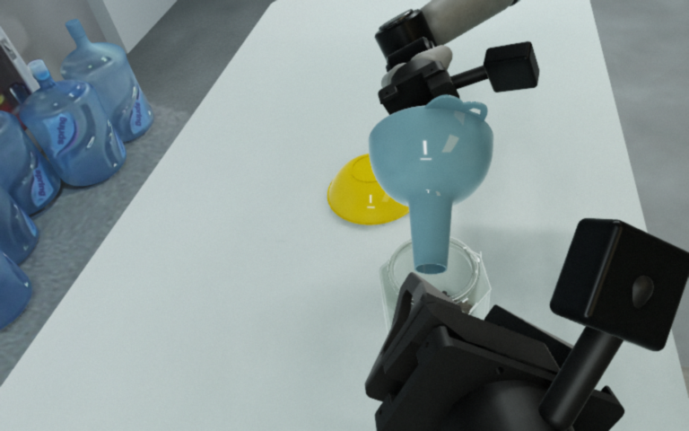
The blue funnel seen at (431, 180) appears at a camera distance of 37.8 centimetres.
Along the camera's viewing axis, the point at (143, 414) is 60.1 centimetres out.
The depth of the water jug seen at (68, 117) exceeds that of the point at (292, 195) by 109.9 centimetres.
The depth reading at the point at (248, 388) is 60.5 centimetres.
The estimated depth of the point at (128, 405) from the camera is 61.1 centimetres.
